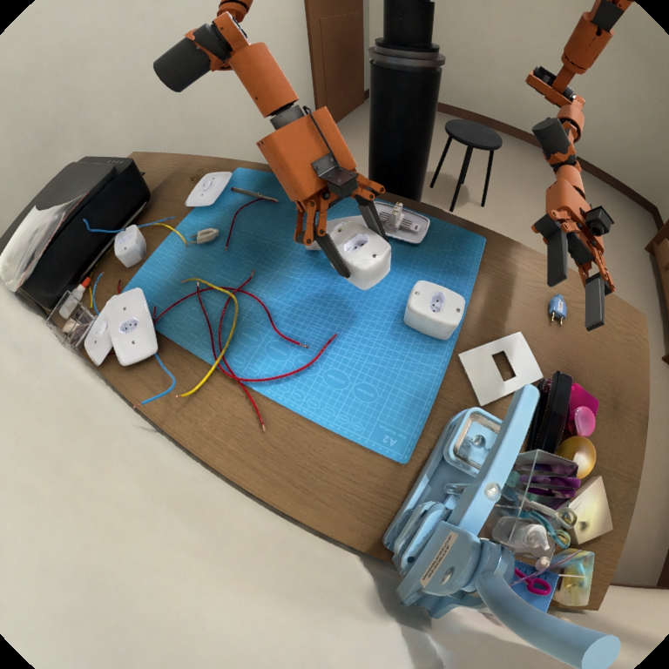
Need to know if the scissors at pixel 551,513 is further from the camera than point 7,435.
yep
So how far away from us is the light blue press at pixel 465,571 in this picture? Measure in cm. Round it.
14 centimeters
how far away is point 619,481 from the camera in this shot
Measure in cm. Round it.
31 centimeters
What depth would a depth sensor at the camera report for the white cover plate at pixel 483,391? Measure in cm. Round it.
40 centimeters
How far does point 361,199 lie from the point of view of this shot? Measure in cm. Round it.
36 centimeters
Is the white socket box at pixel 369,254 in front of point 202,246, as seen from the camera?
yep
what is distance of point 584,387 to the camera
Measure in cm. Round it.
39 centimeters
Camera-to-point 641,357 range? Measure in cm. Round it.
40 centimeters
